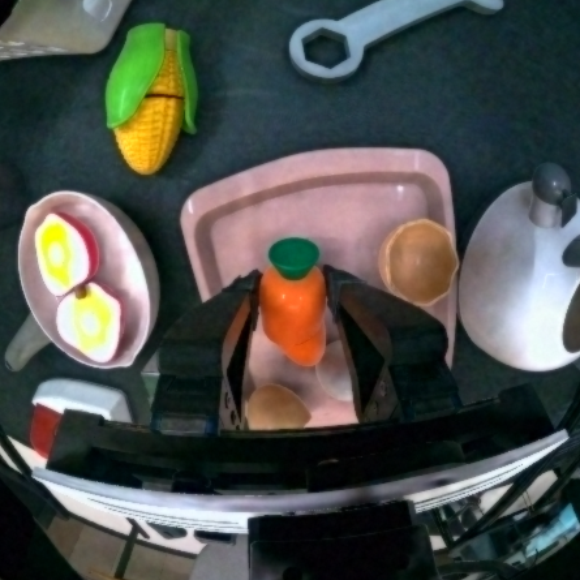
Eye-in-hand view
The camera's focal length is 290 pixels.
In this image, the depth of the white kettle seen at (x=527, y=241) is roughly 11cm.
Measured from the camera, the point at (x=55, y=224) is 13cm away.
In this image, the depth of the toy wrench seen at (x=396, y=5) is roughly 10cm.
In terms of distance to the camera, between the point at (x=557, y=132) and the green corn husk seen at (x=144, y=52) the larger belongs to the point at (x=557, y=132).
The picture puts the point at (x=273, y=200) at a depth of 15cm.
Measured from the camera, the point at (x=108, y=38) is 11cm away.
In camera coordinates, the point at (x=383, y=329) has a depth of 8cm.
